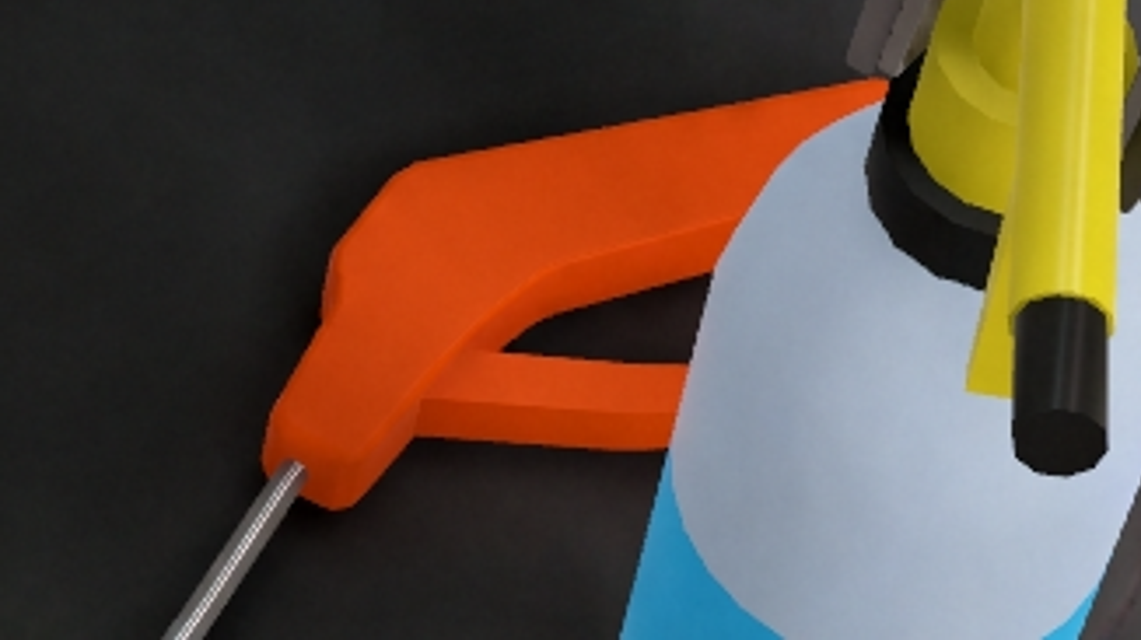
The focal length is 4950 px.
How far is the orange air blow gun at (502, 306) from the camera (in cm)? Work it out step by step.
Actual span ≈ 6.1 cm
Edge pixels: (441, 157), (560, 447)
Span in the image = √((560 − 441)² + (447 − 157)²) = 313 px
Depth = focal length × actual span ÷ span in the image = 4950 × 6.1 ÷ 313 = 96.5 cm
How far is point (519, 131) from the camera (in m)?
0.981
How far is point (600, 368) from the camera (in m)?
0.930
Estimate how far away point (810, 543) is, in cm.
72.5
